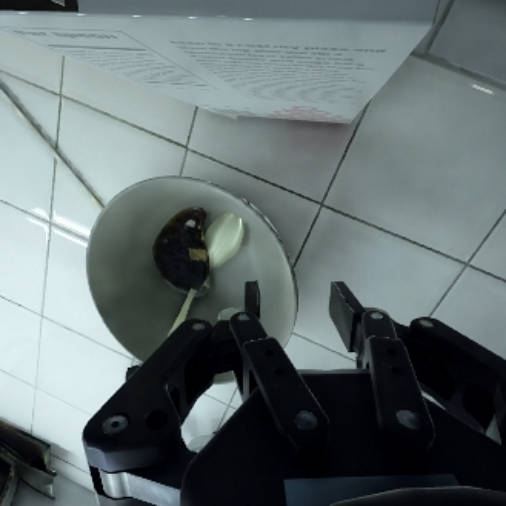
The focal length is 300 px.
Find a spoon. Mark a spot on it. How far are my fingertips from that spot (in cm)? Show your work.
Where the fingertips would meet: pixel (294, 295), depth: about 17.4 cm
Spoon: pixel (228, 234), depth: about 23.6 cm
Forward = object depth - fingertip depth = 23.6 - 17.4 = 6.2 cm
Right of the fingertips: about -4.4 cm
Down from the fingertips: about -4.0 cm
Distance = sqrt(forward^2 + right^2 + down^2) = sqrt(6.2^2 + (-4.4)^2 + (-4.0)^2) = 8.6 cm
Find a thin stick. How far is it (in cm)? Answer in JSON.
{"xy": [14, 105], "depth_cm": 24.3}
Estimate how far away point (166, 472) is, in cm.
7.4
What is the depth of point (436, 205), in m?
0.204
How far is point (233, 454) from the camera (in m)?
0.071
